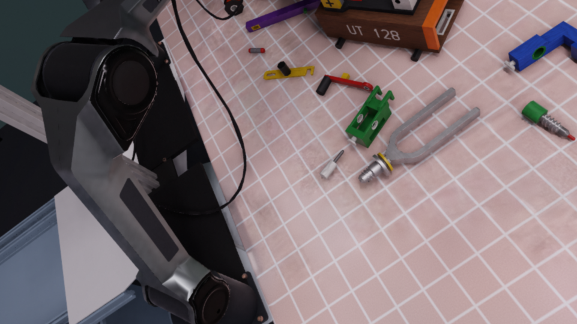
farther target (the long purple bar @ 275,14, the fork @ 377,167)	the long purple bar
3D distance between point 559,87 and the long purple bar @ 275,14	19.8 inches
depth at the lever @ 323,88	28.9 inches
